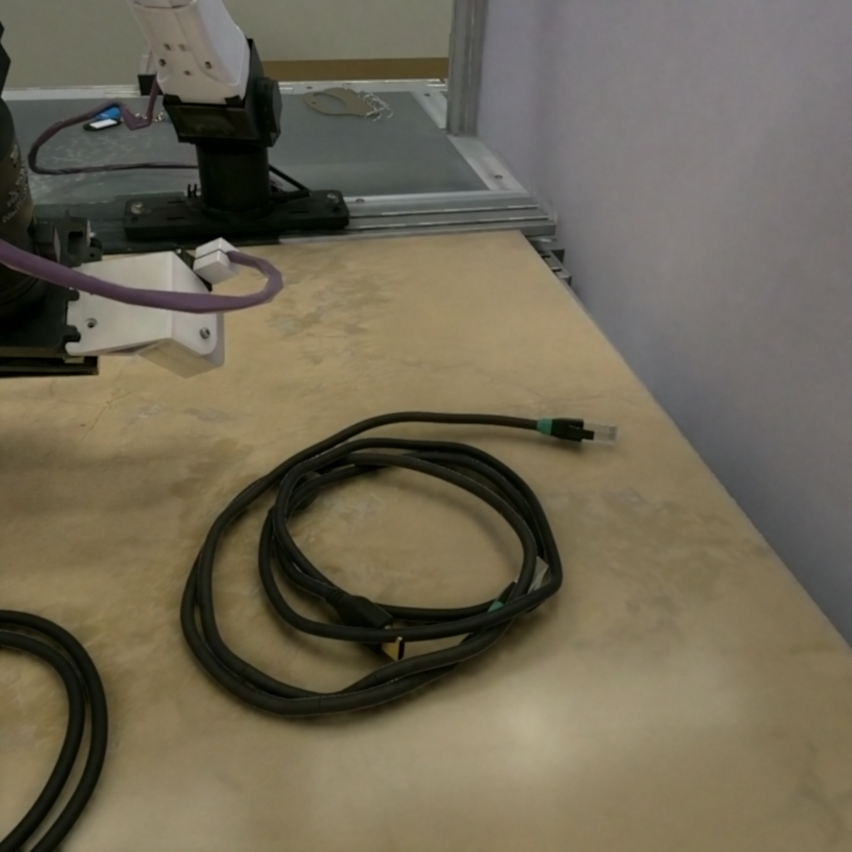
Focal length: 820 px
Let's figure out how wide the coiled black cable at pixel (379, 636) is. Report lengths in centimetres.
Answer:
15.4 centimetres
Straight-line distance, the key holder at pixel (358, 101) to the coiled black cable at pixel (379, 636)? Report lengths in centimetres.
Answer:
92.3 centimetres
